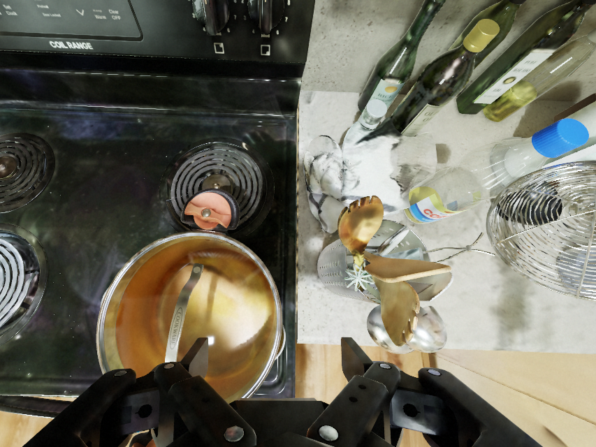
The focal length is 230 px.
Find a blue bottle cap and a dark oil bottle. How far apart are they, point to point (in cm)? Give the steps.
Blue bottle cap: at (560, 141), depth ~ 26.2 cm
Dark oil bottle: at (423, 103), depth ~ 43.9 cm
Difference in the image plane ~ 14.1 cm
Depth difference = 43.9 - 26.2 = 17.7 cm
Distance = sqrt(difference in the image plane**2 + depth difference**2) = sqrt(14.1**2 + 17.7**2) = 22.6 cm
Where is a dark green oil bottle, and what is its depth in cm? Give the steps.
Location: (492, 80)
Edge pixels: (515, 39), (537, 65)
Apparent size = sqrt((537 - 515)**2 + (65 - 39)**2) = 34 px
True size ~ 6.7 cm
Distance from the camera = focal length * true size / apparent size = 230 * 6.7 / 34 = 45.3 cm
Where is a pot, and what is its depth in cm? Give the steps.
Location: (204, 202)
Edge pixels: (183, 205), (239, 215)
Apparent size = sqrt((239 - 183)**2 + (215 - 205)**2) = 57 px
True size ~ 7.8 cm
Distance from the camera = focal length * true size / apparent size = 230 * 7.8 / 57 = 31.5 cm
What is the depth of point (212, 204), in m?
0.32
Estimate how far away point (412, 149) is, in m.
0.51
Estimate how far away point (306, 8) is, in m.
0.32
